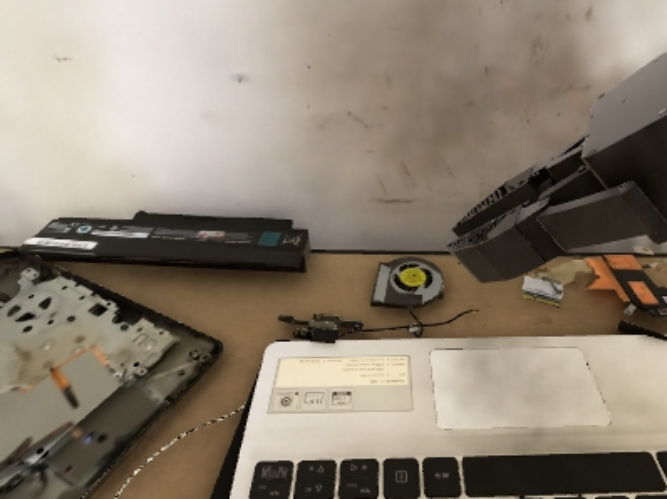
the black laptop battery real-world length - 210 mm
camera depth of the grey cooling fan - 326 mm
